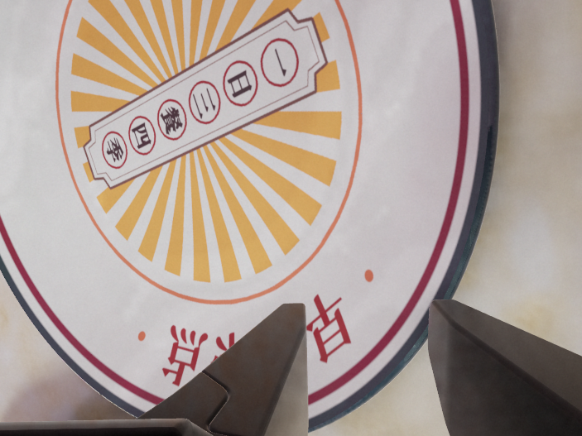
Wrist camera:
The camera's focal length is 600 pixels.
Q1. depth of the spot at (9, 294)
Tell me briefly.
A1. Around 27.7 cm.

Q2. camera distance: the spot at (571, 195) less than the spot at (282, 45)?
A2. yes

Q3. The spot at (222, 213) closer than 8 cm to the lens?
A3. no

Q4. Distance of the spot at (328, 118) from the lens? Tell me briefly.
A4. 16.1 cm.

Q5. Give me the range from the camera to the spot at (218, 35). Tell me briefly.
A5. 17.6 cm from the camera.

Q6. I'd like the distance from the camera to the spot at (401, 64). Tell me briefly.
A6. Around 14.0 cm.

